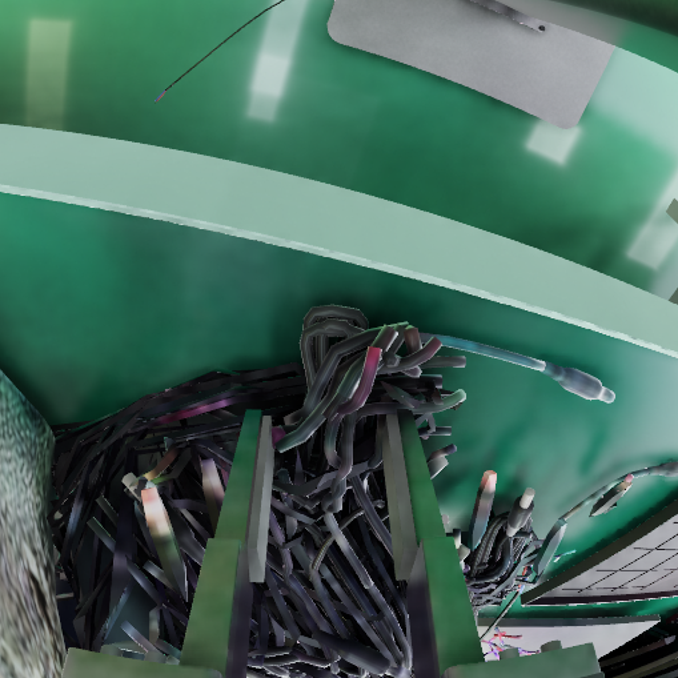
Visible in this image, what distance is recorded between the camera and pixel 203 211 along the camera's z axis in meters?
0.121

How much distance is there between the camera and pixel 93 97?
0.753m

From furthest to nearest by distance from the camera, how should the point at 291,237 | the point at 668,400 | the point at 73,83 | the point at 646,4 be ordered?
1. the point at 73,83
2. the point at 646,4
3. the point at 668,400
4. the point at 291,237

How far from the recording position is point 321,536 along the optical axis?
15.6cm

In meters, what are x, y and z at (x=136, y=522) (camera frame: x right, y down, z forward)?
(-0.068, 0.062, 0.147)

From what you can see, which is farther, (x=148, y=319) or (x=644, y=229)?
(x=644, y=229)

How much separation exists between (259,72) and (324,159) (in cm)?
20.3

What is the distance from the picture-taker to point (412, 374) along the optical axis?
12.6cm

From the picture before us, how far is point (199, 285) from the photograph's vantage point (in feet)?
0.431

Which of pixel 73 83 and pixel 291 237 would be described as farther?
pixel 73 83

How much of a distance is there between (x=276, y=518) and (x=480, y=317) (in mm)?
89

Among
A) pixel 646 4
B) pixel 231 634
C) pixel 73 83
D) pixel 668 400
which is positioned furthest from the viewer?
pixel 73 83

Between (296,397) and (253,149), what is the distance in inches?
31.75

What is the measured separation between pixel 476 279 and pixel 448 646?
0.099 metres

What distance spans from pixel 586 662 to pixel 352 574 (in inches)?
4.16

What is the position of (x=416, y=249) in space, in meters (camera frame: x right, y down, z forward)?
(0.022, -0.026, 0.140)

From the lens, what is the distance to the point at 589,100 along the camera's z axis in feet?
2.559

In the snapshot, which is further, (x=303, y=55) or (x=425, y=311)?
(x=303, y=55)

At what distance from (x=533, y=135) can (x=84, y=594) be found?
3.155 feet

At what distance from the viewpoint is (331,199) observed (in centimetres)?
14.8

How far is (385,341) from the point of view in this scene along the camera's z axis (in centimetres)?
11.4

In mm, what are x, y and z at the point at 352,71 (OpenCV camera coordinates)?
(26, -458, 758)

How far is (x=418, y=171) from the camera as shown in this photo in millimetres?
891
